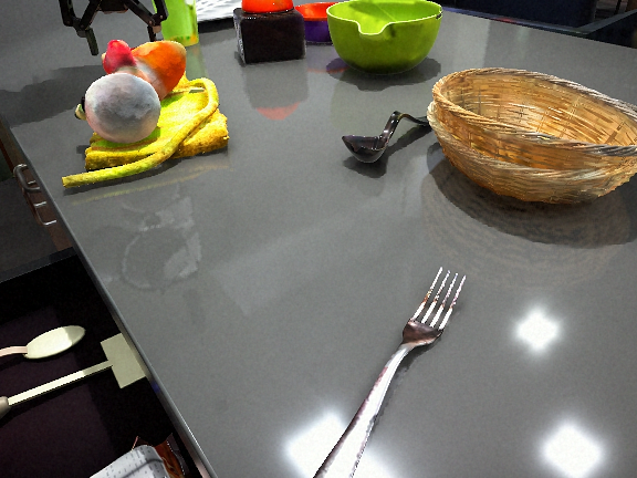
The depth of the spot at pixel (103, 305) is 56.5 cm.
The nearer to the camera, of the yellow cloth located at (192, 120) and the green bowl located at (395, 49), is the yellow cloth.
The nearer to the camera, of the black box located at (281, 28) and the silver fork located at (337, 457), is the silver fork.
